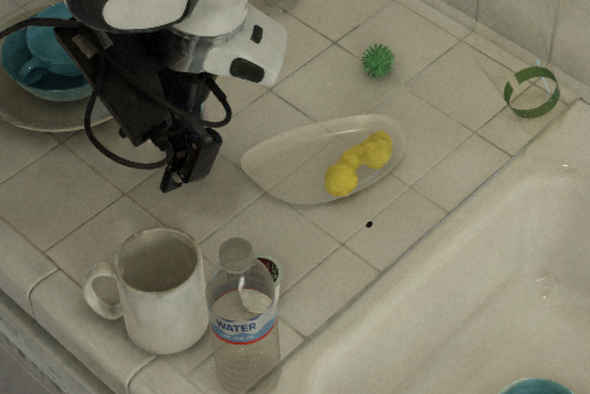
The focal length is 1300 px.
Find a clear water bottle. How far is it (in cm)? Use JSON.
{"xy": [247, 339], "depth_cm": 117.4}
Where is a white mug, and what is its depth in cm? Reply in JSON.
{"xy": [167, 307], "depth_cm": 123.2}
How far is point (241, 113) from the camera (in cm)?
152.3
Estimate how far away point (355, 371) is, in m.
1.35
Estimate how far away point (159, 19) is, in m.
1.05
